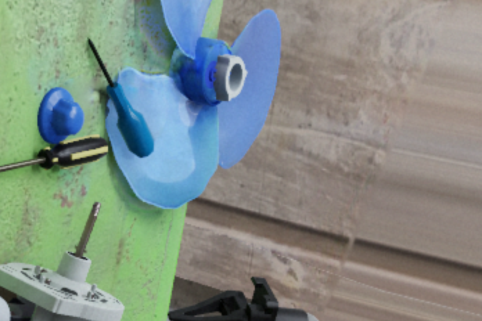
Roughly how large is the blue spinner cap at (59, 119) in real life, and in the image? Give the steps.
Real size: about 4.5 cm
Edges: (46, 92), (68, 135)
Size in pixels = sqrt((68 - 46)^2 + (135 - 92)^2) = 48 px
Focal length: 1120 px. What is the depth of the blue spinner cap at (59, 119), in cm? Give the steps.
Distance = focal length * real size / size in pixels = 1120 * 4.5 / 48 = 105.0 cm
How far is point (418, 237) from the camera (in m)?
1.685
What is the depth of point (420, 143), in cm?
165.4
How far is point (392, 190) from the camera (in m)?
1.688
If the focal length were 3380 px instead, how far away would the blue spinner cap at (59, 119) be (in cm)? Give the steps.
Distance = focal length * real size / size in pixels = 3380 * 4.5 / 48 = 316.9 cm
